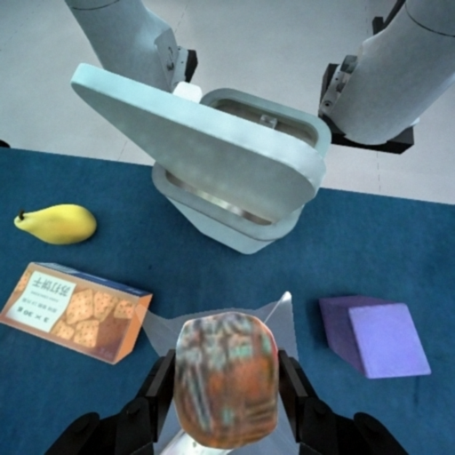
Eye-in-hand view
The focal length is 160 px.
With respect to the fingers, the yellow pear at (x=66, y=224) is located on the left.
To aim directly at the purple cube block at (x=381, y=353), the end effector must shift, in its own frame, down.
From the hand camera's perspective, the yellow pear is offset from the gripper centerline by 11 centimetres up.
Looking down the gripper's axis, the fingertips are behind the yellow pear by 13 centimetres.
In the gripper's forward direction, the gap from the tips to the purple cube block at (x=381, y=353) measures 6 centimetres.
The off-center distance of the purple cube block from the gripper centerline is 17 centimetres to the right.
